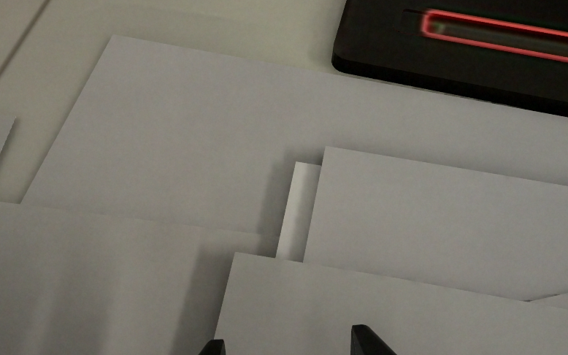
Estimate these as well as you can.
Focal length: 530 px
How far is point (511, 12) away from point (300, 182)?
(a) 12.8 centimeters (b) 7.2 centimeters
(a)

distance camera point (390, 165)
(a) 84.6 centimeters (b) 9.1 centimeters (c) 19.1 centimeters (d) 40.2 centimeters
(c)

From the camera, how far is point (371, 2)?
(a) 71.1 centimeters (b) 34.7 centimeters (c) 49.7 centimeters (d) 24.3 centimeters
(d)

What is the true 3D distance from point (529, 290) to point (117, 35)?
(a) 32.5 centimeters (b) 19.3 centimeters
(b)

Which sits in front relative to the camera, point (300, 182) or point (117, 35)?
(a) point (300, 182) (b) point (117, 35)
(a)

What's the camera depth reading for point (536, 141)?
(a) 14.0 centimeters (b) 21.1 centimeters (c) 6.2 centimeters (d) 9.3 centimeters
(b)

